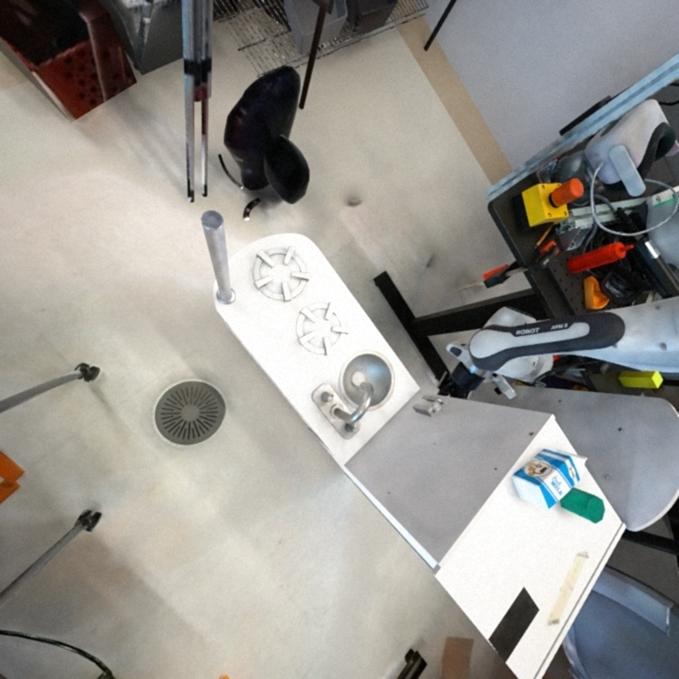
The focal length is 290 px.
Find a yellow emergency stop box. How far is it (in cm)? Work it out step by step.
Pixel: (547, 206)
Opposite edges: (545, 184), (554, 223)
Size in the image = √((554 - 545)² + (223 - 184)²) = 40 px
True size ≈ 8.2 cm
Depth = focal length · true size / size in the image = 290 · 8.2 / 40 = 59.5 cm
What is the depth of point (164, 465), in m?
0.994
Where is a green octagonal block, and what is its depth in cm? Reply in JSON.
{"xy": [579, 507], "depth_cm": 42.5}
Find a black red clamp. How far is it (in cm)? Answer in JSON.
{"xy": [507, 270], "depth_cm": 66.3}
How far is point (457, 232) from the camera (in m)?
1.473
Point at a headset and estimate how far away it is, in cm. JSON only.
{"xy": [629, 157], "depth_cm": 55.3}
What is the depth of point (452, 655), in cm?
127.6
